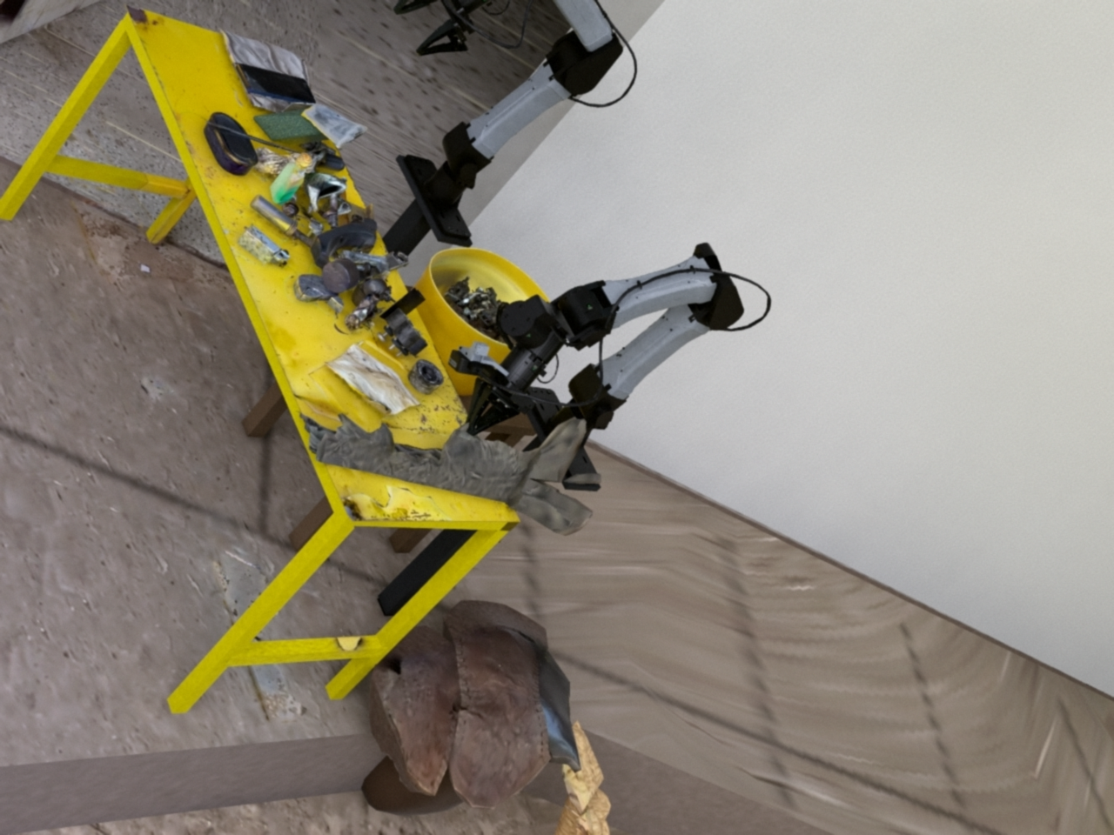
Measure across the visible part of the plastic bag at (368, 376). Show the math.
Actual size ≈ 12.9 cm
Opposite edges: (343, 353), (405, 408)
Size in the image = √((405 − 343)² + (408 − 353)²) = 83 px
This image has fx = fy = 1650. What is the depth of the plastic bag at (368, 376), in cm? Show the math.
Distance from the camera = focal length × actual size ÷ size in the image = 1650 × 12.9 ÷ 83 = 256.4 cm
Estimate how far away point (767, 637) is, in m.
3.855
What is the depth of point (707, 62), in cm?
321.2
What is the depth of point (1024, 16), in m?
3.211
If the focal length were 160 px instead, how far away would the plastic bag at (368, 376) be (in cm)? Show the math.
Distance from the camera = focal length × actual size ÷ size in the image = 160 × 12.9 ÷ 83 = 24.9 cm
